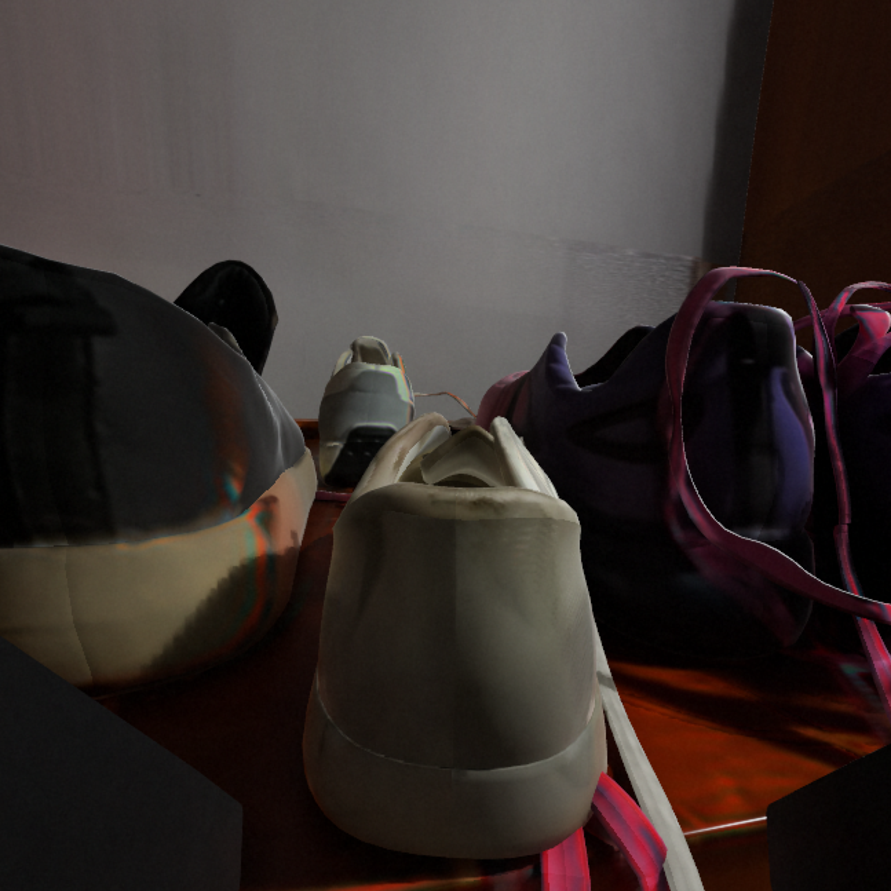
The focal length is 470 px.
1. State the lateral offset of the pink purple sneaker at column 660, row 442 with respect to the gripper tips. Give it in inches. Positive means right.
2.4
2. alignment move for the grey black sneaker at column 159, row 519? Give it in inches. Use signs: + is right and up.
[-3.4, 1.7]
3. What is the lateral distance, with direction, from the gripper tips to the white sneaker at column 423, row 676? Give it in inches. Positive means right.
-0.5
4. Is the point at column 639, row 778 inside 2.7 inches of the manipulator's finger tips?
Yes.
5. alignment move for the point at column 373, row 658? Give it in inches. Use signs: + is right and up.
[-0.8, 0.9]
6. camera view, up or down, to get the fingers pointed at the pink purple sneaker at column 660, row 442
up
